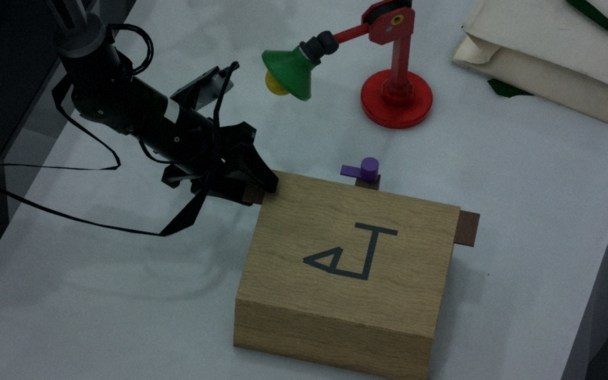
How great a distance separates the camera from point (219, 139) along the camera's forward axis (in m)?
2.44

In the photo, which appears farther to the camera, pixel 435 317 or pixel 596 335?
pixel 596 335

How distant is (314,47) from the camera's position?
8.455ft

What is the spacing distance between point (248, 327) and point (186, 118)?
24.0cm

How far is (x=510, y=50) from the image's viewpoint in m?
2.77

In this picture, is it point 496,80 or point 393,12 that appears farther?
point 496,80

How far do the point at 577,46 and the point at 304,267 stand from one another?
49.2 centimetres

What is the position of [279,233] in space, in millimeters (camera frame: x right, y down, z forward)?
(-27, 48, 2501)

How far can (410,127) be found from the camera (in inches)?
107.25

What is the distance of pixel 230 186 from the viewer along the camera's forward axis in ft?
8.31

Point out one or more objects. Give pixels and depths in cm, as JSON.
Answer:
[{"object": "box", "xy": [370, 310], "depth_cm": 244.4}, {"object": "lamp shade", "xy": [285, 63], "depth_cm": 257.5}, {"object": "lamp stem", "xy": [382, 18], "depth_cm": 258.6}]

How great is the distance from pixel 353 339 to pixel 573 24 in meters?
0.55

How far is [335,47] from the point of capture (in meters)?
2.59

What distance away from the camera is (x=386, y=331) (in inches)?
95.78

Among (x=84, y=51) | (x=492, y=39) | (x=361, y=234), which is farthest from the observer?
(x=492, y=39)

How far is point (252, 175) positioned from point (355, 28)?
0.756ft

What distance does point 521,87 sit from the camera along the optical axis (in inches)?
109.06

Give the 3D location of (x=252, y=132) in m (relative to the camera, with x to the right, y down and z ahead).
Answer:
(-0.057, -0.062, 2.456)
